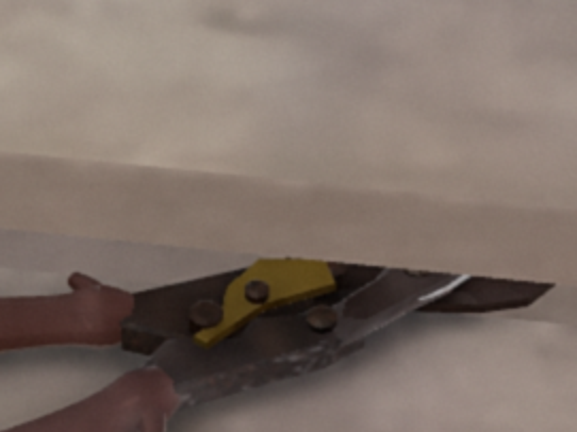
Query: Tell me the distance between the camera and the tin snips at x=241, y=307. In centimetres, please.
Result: 166
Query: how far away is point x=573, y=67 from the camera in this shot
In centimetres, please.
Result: 146
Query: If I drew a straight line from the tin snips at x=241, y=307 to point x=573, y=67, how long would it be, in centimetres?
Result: 24
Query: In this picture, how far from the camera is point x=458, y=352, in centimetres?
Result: 168
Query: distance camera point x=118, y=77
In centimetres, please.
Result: 146
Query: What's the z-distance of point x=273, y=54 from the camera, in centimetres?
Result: 146
